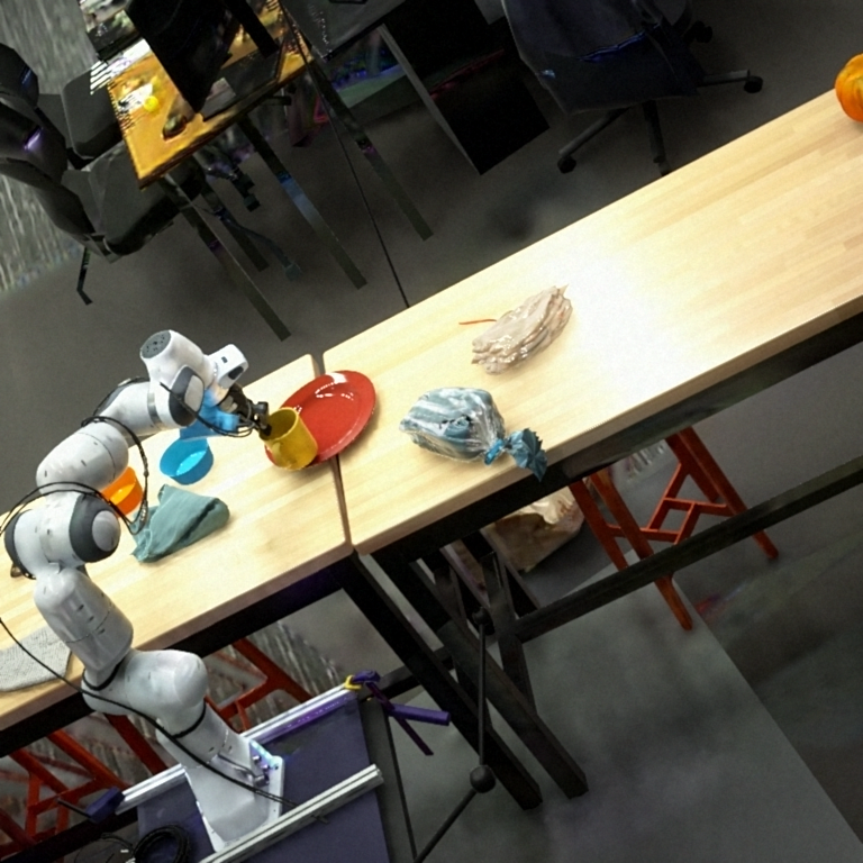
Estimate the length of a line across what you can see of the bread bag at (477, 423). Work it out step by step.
Real size ≈ 14.1 cm
Edge pixels: (468, 462), (486, 391)
Apparent size = √((486 - 468)² + (462 - 391)²) = 73 px
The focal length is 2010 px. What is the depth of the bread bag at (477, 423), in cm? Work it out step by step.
Distance from the camera = focal length × real size / apparent size = 2010 × 14.1 / 73 = 388.2 cm
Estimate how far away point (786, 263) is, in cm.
371.2
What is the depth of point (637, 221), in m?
4.012
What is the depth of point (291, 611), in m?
3.906
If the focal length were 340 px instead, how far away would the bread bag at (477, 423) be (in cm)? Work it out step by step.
Distance from the camera = focal length × real size / apparent size = 340 × 14.1 / 73 = 65.7 cm
